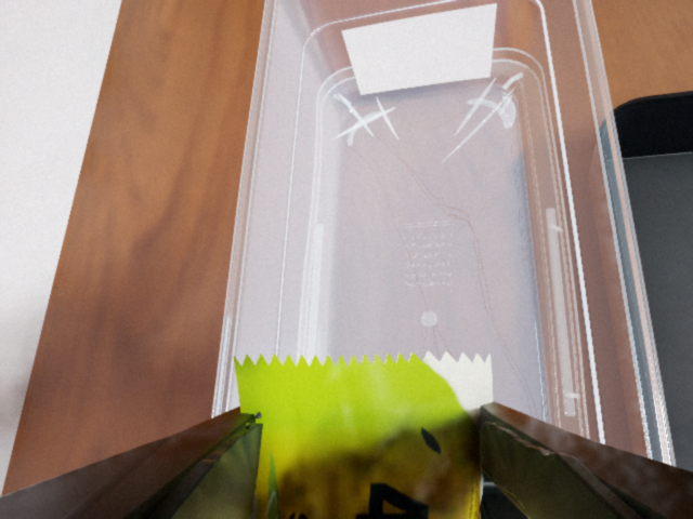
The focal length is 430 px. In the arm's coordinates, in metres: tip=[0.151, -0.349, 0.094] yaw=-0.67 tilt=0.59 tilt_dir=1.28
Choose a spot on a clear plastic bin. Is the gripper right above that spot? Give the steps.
Clear plastic bin: at (509, 297)
Spot straight below the gripper: (423, 416)
Gap right in the picture ≈ 0.048 m
Gap up in the picture ≈ 0.060 m
Picture right, in the arm's axes = (cos(yaw), sin(yaw)) = (cos(-0.67), sin(-0.67)) = (0.784, -0.621)
Picture up, in the arm's axes = (-sin(yaw), cos(yaw)) = (0.621, 0.784)
Move = gap right × picture right + gap up × picture up = 0.048 × (0.784, -0.621) + 0.060 × (0.621, 0.784) = (0.075, 0.017) m
Goal = tip + move = (0.151, -0.349) + (0.075, 0.017) = (0.226, -0.332) m
Distance to move = √(0.075² + 0.017²) = 0.077 m
Lined up (within 0.02 m)? 0.077 ≥ 0.02, so no
